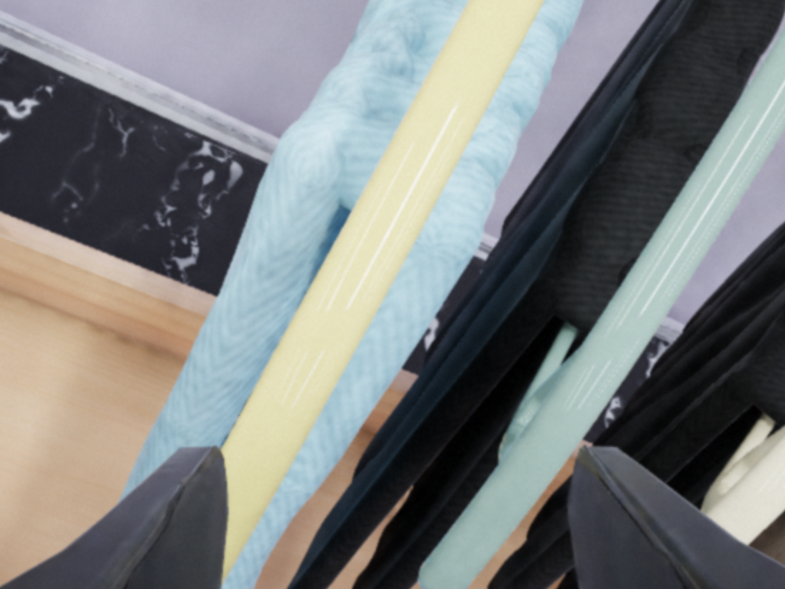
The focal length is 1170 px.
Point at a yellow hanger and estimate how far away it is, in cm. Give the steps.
Position in the image: (481, 24)
Endpoints: (377, 165), (438, 198)
Apparent size = √((438 − 377)² + (198 − 165)²) = 69 px
Real size ≈ 1.1 cm
Depth = focal length × real size / apparent size = 1170 × 1.1 / 69 = 18.7 cm
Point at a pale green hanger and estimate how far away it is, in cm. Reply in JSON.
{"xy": [771, 102], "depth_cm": 24.3}
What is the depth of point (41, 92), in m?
0.77
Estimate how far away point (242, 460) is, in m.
0.19
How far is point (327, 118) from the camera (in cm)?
25.6
